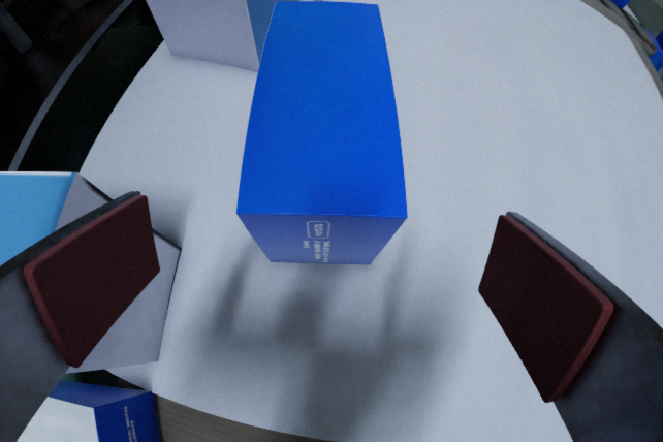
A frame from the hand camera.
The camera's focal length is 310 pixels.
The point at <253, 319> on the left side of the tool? Yes.
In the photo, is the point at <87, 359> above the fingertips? No.
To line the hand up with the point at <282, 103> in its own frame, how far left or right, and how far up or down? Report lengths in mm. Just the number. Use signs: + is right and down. [-22, -35]
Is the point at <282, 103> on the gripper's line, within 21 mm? No.
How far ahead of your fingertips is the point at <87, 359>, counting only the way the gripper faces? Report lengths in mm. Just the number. 7
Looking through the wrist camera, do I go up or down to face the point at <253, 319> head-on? down
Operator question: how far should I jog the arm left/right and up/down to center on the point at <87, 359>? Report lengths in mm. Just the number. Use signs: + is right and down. [-118, 71]
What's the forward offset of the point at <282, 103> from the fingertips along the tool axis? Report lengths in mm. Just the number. 85
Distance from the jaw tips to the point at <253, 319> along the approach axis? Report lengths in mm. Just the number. 93
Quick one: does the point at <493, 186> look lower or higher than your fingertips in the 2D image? Higher.
